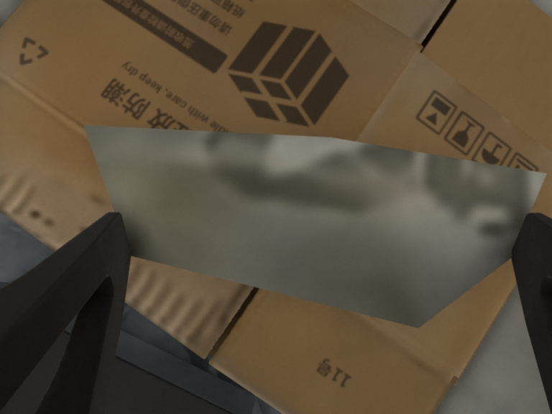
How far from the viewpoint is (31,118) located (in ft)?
0.66

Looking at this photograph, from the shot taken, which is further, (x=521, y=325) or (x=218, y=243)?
(x=521, y=325)

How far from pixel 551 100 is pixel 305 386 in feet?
0.48

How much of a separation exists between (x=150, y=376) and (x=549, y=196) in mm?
680

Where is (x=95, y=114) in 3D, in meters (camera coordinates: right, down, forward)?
(-0.068, -0.035, 0.201)

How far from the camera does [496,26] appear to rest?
21.1 centimetres

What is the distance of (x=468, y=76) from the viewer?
208mm

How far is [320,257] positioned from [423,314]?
2.8 centimetres

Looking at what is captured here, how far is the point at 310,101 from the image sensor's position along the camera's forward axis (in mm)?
202

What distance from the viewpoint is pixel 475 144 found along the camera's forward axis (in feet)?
0.68

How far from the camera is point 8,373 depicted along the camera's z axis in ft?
0.24

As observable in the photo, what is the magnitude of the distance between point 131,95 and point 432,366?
0.499ft

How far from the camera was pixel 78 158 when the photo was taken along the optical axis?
0.651ft

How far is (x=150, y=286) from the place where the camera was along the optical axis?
19.0 centimetres

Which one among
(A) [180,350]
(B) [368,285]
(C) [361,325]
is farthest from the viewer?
(A) [180,350]

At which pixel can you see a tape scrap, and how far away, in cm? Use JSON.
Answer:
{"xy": [195, 190], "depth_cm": 13.0}

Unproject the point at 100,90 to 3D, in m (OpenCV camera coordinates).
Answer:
(-0.067, -0.044, 0.203)

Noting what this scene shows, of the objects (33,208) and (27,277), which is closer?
(27,277)
